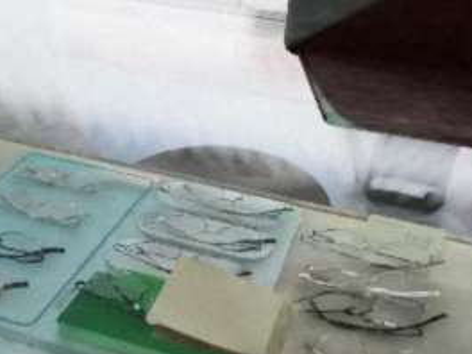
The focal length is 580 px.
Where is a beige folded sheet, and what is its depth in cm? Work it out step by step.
Position in the image: (245, 331)
Edge pixels: (161, 292), (285, 342)
Apparent size = √((285 − 161)² + (342 − 292)²) = 134 px
Physical size ≈ 5.8 cm
Distance from the camera = focal length × physical size ÷ apparent size = 580 × 5.8 ÷ 134 = 25.1 cm
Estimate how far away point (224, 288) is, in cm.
25.7
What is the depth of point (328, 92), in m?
0.428
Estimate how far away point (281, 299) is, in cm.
25.4
